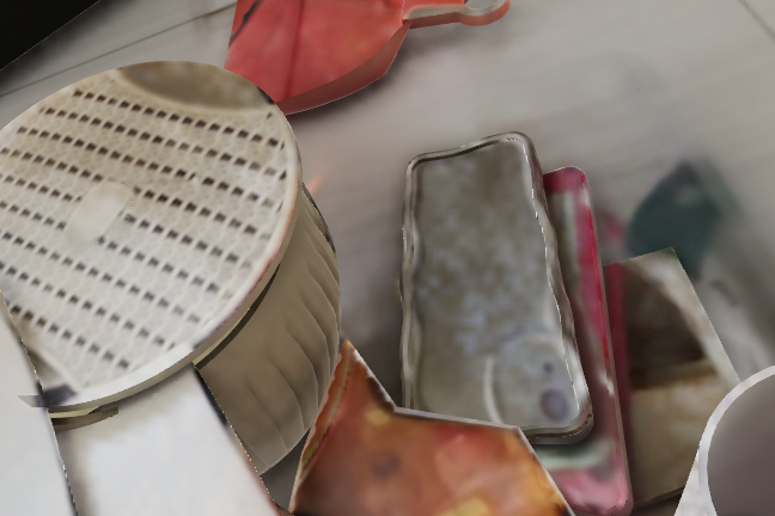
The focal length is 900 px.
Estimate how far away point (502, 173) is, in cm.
48.3
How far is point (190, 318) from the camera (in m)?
0.346
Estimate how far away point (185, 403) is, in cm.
33.3
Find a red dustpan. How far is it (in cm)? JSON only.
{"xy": [315, 45], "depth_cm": 62.1}
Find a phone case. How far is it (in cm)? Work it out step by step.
Pixel: (471, 197)
Edge pixels: (403, 316), (563, 282)
Apparent span = √((563 − 403)² + (316 − 282)²) = 164 px
True span ≈ 8.0 cm
Distance from the camera = focal length × true span ÷ apparent span = 900 × 8.0 ÷ 164 = 43.9 cm
